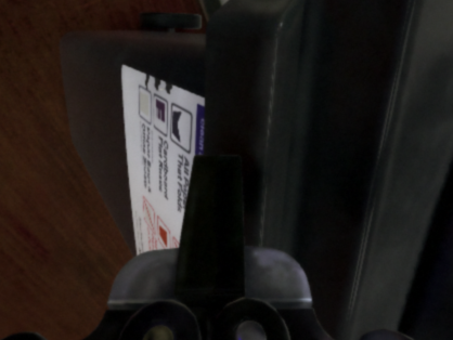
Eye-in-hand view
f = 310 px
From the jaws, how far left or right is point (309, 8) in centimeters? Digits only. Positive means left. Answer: -2.3
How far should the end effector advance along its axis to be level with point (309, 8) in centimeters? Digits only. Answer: 1.7
